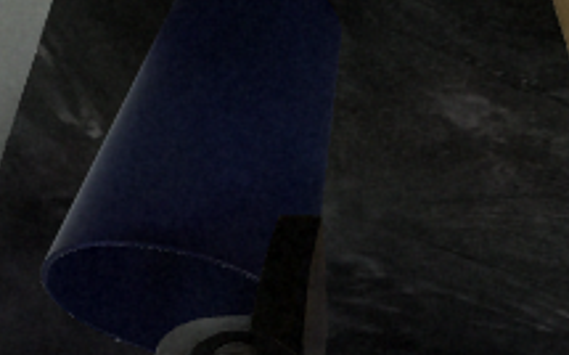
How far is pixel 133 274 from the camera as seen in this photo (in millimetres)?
342

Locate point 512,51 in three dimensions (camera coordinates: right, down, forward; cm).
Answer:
(8.3, -4.6, 34.9)

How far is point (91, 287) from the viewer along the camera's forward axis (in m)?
0.329

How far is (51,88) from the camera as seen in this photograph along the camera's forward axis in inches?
16.99

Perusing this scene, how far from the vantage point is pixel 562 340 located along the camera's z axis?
542 mm

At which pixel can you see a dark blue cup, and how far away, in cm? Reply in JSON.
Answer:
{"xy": [252, 109], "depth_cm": 30.1}

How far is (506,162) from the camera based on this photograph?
0.408 m

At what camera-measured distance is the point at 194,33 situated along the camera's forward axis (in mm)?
320

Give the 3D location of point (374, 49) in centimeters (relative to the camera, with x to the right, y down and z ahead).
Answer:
(3.4, -4.8, 36.4)

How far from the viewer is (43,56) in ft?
1.354

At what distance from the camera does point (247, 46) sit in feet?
1.030

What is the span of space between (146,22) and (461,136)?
0.438 feet
